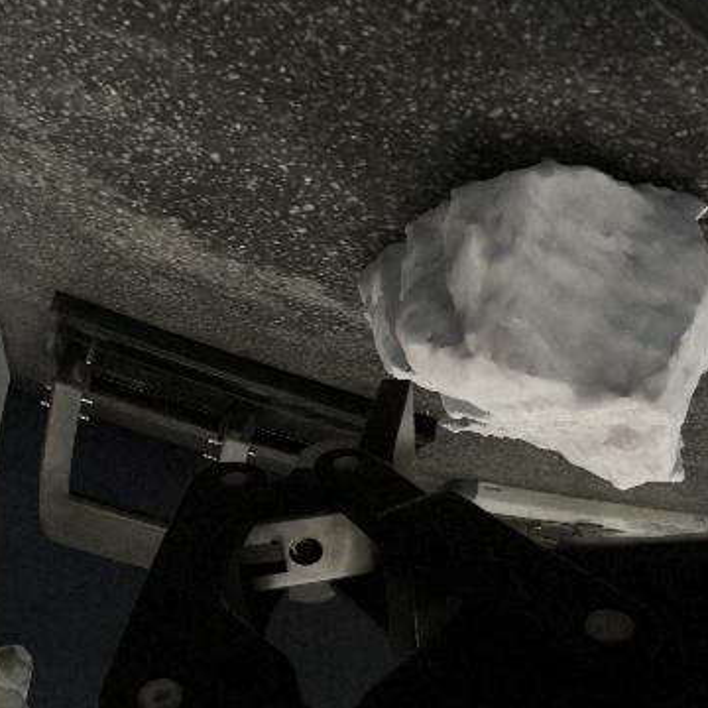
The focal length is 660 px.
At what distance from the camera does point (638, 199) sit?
0.18 metres

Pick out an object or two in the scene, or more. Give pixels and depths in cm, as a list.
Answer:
- hole punch [89, 337]: 37.4 cm

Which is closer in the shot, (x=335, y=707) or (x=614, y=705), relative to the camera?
(x=614, y=705)

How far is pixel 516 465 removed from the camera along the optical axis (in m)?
0.52

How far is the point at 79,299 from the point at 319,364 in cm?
14.8

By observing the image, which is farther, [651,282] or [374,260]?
[374,260]

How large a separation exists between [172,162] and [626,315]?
0.17 m

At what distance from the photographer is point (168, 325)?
0.38 meters

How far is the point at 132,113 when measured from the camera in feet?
0.69

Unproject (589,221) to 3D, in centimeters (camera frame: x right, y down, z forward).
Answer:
(6.5, -3.7, 17.1)

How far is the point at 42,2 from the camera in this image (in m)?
0.17

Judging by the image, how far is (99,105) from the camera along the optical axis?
20.7cm

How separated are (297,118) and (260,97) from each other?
14 millimetres

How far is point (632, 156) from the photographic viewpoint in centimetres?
18.1

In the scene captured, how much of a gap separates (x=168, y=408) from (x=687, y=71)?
0.37m

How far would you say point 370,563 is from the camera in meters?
0.11

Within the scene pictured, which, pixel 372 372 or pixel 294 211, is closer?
pixel 294 211

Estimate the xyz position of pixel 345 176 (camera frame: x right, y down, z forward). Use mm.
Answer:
(-4, -61, 221)
